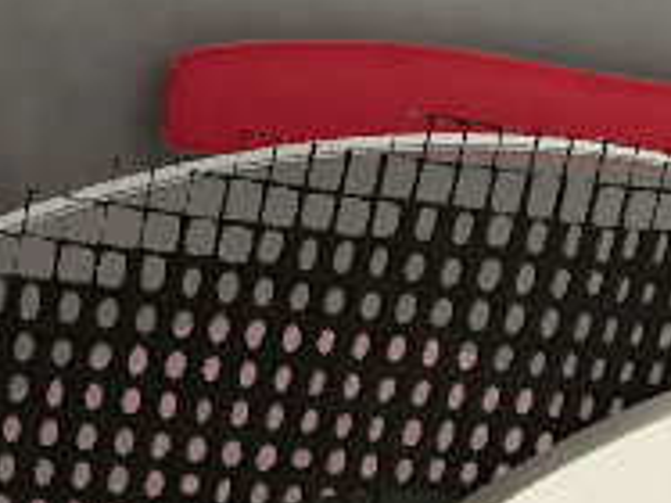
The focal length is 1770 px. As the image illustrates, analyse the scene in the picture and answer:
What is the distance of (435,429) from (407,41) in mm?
103

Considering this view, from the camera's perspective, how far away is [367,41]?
28.9 cm

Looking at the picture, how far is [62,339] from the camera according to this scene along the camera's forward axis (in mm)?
196

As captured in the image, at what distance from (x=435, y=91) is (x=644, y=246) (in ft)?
0.286

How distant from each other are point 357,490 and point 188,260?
1.45 inches

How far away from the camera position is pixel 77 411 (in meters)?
0.199

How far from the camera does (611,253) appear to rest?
20.7 centimetres

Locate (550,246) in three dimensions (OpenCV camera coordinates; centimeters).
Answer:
(2.5, -0.1, 20.5)

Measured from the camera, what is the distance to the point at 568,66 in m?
0.304

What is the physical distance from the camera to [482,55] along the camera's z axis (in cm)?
29.3

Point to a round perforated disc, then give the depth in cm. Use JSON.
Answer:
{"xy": [34, 249], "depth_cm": 19.3}

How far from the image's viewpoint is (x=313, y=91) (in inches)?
11.15

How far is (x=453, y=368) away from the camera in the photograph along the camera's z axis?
0.682ft

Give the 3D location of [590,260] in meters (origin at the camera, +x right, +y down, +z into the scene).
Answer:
(0.030, 0.001, 0.207)
